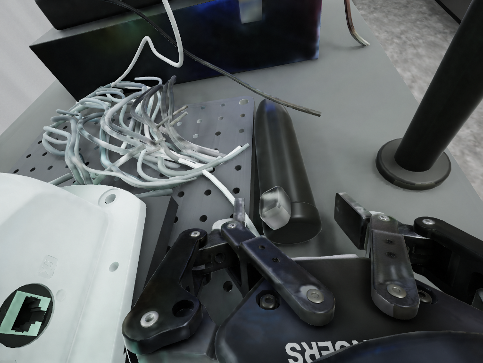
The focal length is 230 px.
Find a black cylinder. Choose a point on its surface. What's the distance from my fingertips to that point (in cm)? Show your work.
Where the fingertips would meet: pixel (287, 205), depth: about 17.1 cm
Black cylinder: pixel (290, 195), depth: about 15.4 cm
Forward = object depth - fingertip depth = 15.4 - 17.1 = -1.7 cm
Right of the fingertips: about -0.1 cm
Down from the fingertips: about -0.8 cm
Straight-line distance = sqrt(forward^2 + right^2 + down^2) = sqrt((-1.7)^2 + (-0.1)^2 + (-0.8)^2) = 1.9 cm
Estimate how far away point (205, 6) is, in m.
0.277
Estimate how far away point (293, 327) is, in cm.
6.6
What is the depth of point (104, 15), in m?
0.320
